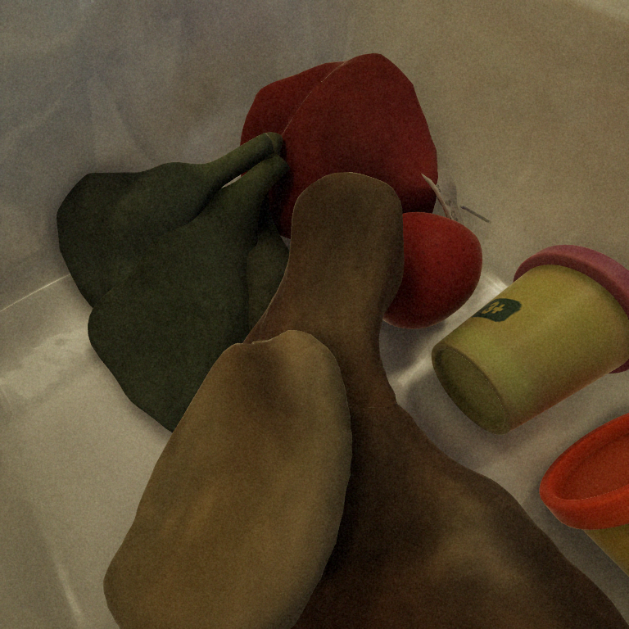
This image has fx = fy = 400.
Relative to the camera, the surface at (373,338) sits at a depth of 98 millimeters.
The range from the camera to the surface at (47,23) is 135 millimeters.
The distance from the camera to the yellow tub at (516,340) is 126 millimeters.
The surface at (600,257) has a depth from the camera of 130 millimeters.
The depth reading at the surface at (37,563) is 124 millimeters.
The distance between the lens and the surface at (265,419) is 75 millimeters.
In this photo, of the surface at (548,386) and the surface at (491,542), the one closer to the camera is the surface at (491,542).
